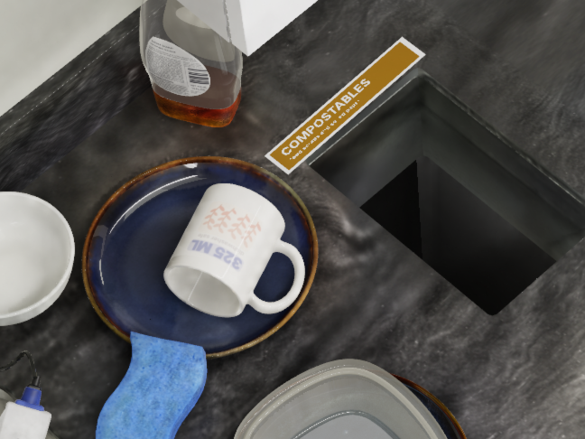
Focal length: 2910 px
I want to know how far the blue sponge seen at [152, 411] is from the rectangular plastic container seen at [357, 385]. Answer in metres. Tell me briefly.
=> About 0.18 meters apart.
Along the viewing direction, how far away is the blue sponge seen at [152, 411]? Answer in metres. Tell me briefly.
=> Somewhere near 2.60 meters.
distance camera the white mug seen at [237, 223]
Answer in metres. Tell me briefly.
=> Around 2.64 meters.
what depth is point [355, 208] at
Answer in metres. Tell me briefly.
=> 2.74 meters, roughly.
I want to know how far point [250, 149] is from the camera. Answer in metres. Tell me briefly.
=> Its depth is about 2.79 meters.
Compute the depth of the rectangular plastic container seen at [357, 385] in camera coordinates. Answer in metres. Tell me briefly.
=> Around 2.59 meters.
